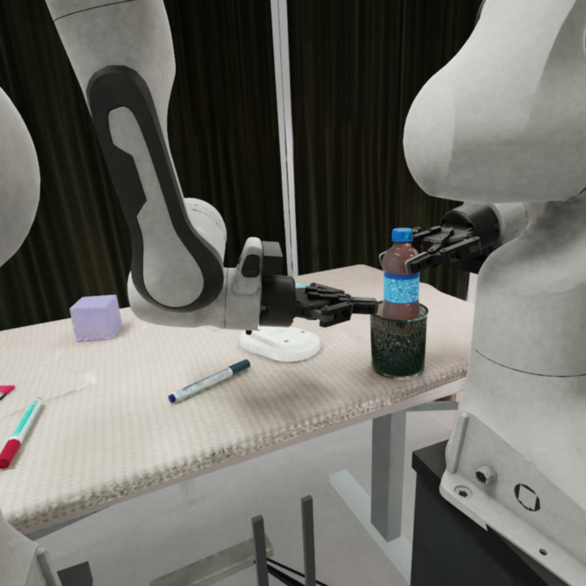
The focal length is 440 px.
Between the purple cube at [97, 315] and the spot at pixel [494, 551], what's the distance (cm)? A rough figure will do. 74
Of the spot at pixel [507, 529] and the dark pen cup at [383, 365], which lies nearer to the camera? spot at pixel [507, 529]
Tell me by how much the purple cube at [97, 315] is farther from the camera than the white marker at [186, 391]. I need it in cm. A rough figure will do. 20
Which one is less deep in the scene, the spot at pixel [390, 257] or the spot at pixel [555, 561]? spot at pixel [555, 561]
